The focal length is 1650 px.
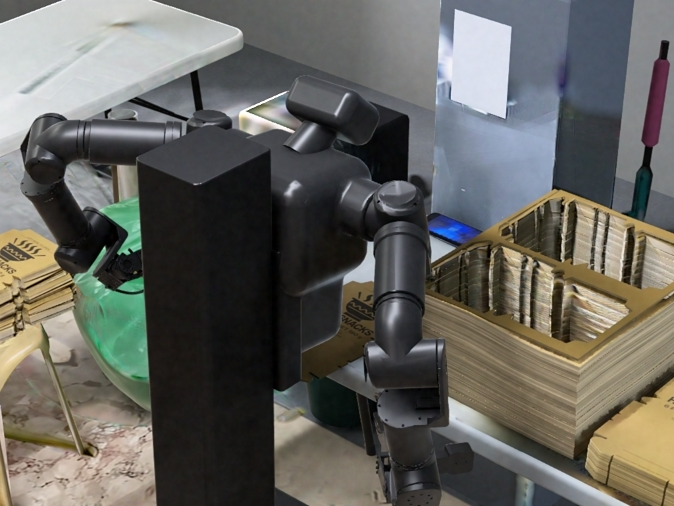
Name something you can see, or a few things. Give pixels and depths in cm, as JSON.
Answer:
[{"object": "pale yellow stool", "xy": [35, 332], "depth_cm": 393.7}]

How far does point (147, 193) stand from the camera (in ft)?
8.885

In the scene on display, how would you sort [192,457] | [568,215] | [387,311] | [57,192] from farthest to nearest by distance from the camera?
1. [568,215]
2. [57,192]
3. [192,457]
4. [387,311]

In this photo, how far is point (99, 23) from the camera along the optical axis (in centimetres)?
481.2

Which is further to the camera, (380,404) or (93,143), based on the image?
(93,143)

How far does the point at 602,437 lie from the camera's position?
2936 millimetres

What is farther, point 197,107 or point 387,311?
point 197,107

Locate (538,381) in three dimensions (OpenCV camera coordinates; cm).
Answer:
(36.4, 23.2, 297.2)

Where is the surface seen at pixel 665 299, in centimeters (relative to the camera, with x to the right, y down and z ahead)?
(61.9, 8.7, 310.4)

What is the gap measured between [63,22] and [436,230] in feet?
5.351

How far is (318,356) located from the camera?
3.268 metres

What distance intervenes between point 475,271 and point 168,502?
0.768m

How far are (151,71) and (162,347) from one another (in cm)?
180.3

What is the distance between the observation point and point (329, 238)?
2.849 meters

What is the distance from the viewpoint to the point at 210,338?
277.2 cm

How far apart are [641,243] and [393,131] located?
80.13 inches

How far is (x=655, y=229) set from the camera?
330.6 centimetres

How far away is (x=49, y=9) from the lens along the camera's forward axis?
4.904 m
